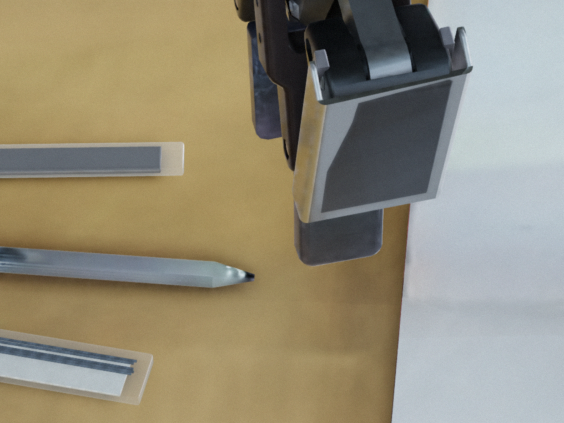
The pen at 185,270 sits 618 mm from the camera.
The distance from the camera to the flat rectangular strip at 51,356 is 599 mm.
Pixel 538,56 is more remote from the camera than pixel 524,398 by 93 mm.
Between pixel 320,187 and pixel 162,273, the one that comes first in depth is pixel 320,187.
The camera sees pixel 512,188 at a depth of 626 mm.
